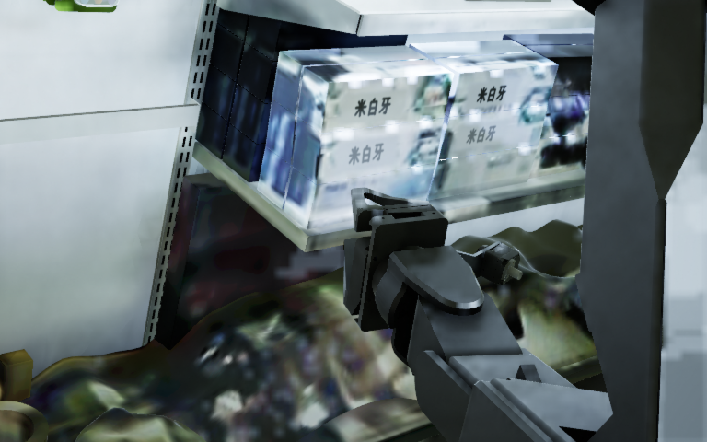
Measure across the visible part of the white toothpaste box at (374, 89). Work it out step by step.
Real size ≈ 8.6 cm
Opposite edges: (373, 62), (377, 126)
Apparent size = √((377 − 373)² + (126 − 62)²) = 64 px
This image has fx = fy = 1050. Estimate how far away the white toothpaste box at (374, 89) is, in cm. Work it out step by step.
Depth = focal length × real size ÷ apparent size = 1050 × 8.6 ÷ 64 = 141.1 cm
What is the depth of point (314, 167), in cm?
131.8
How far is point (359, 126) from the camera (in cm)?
134.3
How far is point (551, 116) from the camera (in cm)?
166.2
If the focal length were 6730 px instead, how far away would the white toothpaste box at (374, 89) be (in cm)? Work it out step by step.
Depth = focal length × real size ÷ apparent size = 6730 × 8.6 ÷ 64 = 904.3 cm
